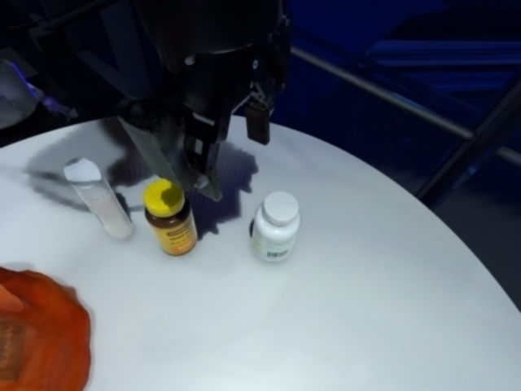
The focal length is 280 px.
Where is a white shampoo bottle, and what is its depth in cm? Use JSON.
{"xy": [112, 215], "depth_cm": 32.2}
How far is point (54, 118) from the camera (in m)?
0.66
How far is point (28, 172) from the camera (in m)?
0.42
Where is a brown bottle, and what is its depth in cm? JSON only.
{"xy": [179, 236], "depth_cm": 32.2}
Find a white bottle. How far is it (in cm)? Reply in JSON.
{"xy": [263, 235], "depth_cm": 31.7}
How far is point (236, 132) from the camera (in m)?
0.51
